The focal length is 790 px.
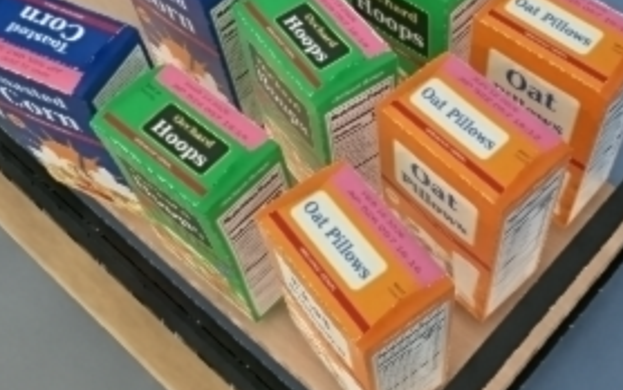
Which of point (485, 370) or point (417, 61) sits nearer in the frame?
point (485, 370)

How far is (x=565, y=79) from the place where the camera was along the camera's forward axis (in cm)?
33.9

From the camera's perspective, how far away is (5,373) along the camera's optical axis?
1295 mm

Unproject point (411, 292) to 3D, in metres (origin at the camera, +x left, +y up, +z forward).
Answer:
(-0.037, -0.036, 0.292)

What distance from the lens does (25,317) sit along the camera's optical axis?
134.1cm

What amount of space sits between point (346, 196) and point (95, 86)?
12.8cm

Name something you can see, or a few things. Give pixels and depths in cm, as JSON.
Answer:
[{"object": "wooden shelf", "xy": [473, 382], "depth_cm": 25.3}, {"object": "orange cereal box", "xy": [453, 191], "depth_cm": 32.9}, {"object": "green cereal box", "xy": [169, 149], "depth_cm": 33.7}]

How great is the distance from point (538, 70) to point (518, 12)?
2.9cm

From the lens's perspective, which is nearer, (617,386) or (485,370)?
(485,370)

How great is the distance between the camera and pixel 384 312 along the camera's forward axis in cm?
28.8

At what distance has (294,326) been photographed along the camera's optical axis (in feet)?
1.371

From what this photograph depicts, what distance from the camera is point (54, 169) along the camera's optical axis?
18.30 inches

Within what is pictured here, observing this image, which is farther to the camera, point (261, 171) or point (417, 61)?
point (417, 61)

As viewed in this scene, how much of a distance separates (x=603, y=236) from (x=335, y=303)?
3.95 inches

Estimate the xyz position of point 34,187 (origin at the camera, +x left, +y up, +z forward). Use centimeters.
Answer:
(17.1, 0.4, 51.7)

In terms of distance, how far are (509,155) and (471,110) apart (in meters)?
0.027

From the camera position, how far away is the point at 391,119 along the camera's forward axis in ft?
1.098

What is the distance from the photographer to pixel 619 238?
1.379 feet
